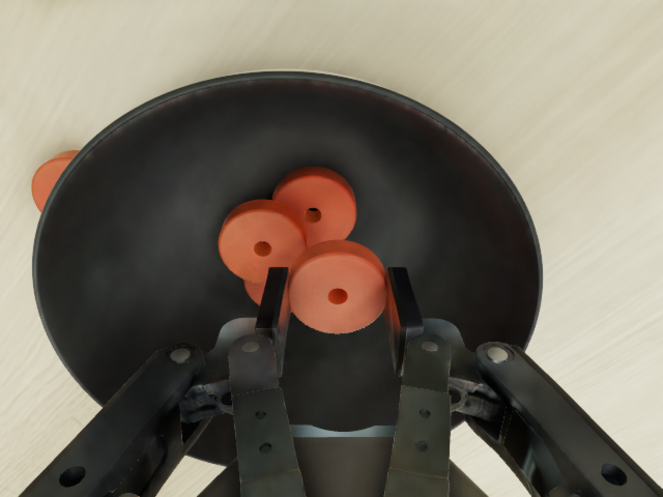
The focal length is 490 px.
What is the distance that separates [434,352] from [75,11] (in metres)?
0.171

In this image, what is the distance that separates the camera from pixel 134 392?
12.4cm

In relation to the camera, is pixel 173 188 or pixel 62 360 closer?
pixel 62 360

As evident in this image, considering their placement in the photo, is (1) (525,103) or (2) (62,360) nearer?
(2) (62,360)

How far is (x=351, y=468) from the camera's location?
107mm

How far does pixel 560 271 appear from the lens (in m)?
0.242

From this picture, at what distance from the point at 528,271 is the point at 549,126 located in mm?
73

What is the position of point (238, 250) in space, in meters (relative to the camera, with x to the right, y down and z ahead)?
(-0.038, 0.001, 0.201)

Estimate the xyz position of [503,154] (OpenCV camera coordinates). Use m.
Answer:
(0.074, -0.040, 0.208)

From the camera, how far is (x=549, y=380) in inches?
5.01

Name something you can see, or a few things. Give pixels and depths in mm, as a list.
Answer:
- orange disc (334, 224): 208 mm

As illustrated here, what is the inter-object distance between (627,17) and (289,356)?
20.4 cm

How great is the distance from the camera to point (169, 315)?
226 mm

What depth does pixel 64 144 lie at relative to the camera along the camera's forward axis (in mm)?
201

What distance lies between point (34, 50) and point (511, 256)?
192mm

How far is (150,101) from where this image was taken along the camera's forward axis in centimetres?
12.6

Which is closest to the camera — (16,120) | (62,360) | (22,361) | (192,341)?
(62,360)

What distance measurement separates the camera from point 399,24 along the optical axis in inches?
7.07
